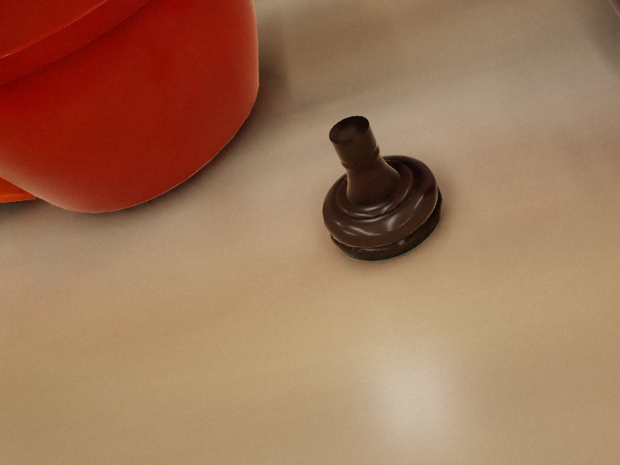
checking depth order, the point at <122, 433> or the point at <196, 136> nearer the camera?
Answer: Looks like the point at <122, 433>.
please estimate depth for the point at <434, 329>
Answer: Maybe 20.4 cm.
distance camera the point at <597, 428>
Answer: It's 17.0 cm away.
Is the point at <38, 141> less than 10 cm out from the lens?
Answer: Nope
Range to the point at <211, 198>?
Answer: About 28.3 cm from the camera.
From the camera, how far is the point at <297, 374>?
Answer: Depth: 21.1 cm.
